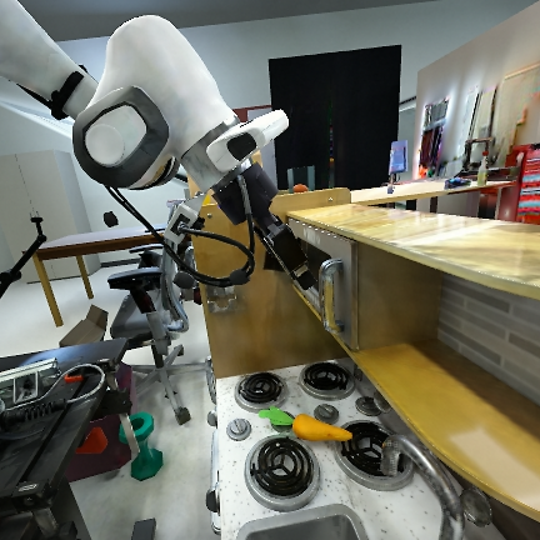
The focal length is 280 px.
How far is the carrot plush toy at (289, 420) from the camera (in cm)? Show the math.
Physical size ≈ 16.0 cm
Edges: (261, 410), (340, 441)
Size in pixels = sqrt((340 - 261)^2 + (441 - 410)^2) = 85 px
Distance = focal length * physical size / size in pixels = 280 * 16.0 / 85 = 52.7 cm
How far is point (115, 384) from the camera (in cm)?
59.7
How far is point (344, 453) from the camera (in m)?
0.508
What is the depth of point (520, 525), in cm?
35.5
